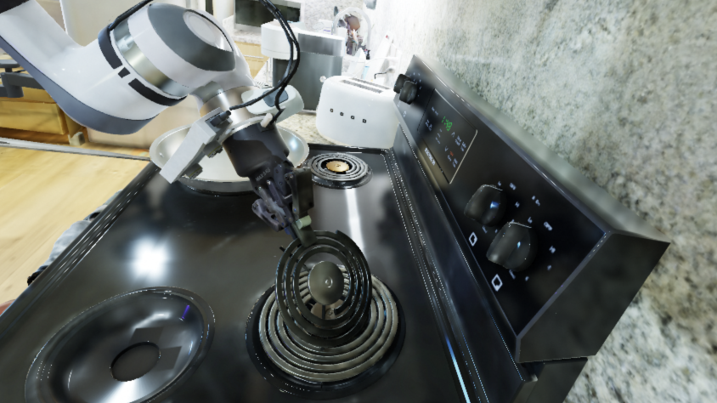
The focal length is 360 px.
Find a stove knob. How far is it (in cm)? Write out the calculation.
Location: (484, 205)
Edge pixels: (478, 222), (497, 186)
Size in pixels = √((497 - 478)² + (222 - 186)²) = 41 px
True size ≈ 5.0 cm
Depth = focal length × true size / size in pixels = 360 × 5.0 / 41 = 43.9 cm
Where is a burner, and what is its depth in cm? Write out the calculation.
Location: (326, 285)
Edge pixels: (309, 246), (342, 343)
Size in pixels = √((342 - 309)² + (343 - 246)²) = 102 px
True size ≈ 13.0 cm
Depth = focal length × true size / size in pixels = 360 × 13.0 / 102 = 45.9 cm
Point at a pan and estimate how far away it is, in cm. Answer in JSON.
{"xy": [157, 154], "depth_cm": 72.6}
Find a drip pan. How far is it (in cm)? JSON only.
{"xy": [127, 372], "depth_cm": 43.1}
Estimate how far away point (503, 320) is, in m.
0.370
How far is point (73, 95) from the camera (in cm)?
38.0
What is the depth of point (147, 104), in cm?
40.6
